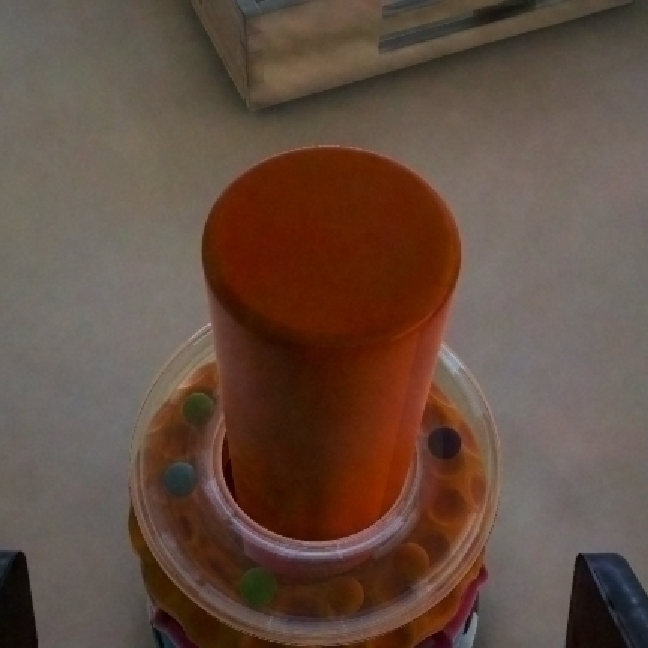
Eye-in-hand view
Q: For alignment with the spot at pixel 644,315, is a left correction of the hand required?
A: No
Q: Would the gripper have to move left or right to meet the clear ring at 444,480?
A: right
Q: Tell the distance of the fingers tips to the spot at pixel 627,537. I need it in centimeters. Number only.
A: 19.6
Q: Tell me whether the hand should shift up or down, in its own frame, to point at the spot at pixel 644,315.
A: down
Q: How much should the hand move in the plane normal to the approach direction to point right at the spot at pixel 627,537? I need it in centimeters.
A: 11.5 to the right, then 8.6 down
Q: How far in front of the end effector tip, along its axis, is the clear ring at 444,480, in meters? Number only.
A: 0.034
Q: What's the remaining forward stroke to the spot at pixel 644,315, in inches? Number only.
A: 8.2
